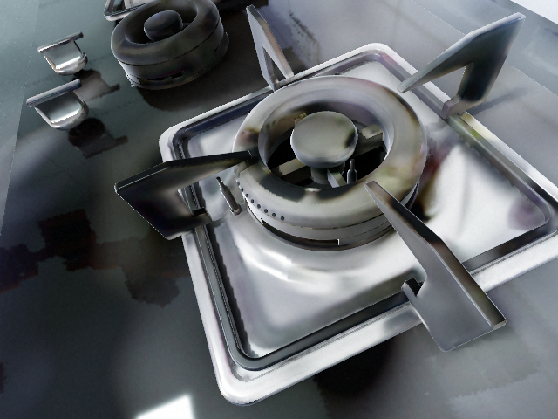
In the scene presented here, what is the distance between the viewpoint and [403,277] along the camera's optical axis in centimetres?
15.6

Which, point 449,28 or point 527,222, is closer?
point 527,222

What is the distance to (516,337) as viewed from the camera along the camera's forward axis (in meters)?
0.135

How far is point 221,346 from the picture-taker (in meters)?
0.149

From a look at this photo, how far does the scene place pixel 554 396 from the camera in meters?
0.123

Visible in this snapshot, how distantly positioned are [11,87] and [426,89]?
44.9cm

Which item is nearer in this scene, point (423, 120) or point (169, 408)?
point (169, 408)

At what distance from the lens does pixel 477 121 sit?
19.2cm

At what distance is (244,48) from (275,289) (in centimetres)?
24.1

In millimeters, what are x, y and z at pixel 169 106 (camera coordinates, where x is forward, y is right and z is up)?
(267, -97, 91)

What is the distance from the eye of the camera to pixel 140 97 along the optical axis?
11.14 inches

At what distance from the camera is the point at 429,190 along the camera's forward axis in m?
0.173

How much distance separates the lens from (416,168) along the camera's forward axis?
0.477ft

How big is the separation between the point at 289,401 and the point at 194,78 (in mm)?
267

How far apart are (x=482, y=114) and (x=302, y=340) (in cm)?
18.7

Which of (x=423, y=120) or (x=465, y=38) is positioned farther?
(x=423, y=120)

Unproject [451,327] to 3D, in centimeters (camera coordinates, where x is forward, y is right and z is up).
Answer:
(11.1, 6.4, -4.4)
